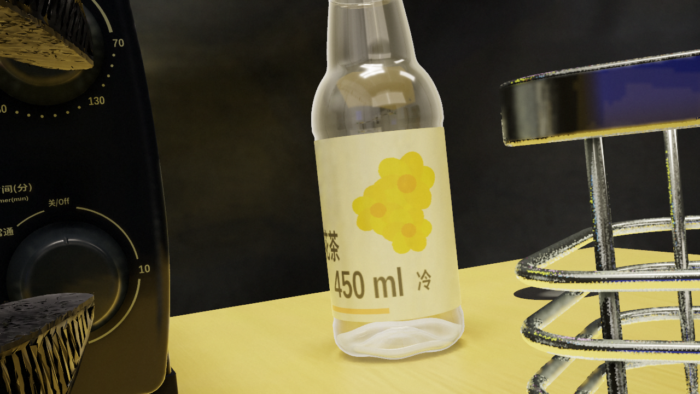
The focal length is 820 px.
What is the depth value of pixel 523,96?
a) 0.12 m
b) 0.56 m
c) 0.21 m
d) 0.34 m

a)

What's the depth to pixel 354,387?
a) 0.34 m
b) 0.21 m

a)

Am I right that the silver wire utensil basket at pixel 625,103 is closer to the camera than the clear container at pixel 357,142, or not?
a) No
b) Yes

b)

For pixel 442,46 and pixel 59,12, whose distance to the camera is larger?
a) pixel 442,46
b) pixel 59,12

a)

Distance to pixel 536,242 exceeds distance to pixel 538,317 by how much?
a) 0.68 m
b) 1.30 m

a)

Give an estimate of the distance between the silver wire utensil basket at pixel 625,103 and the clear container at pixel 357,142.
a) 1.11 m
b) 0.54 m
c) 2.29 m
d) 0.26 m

d)

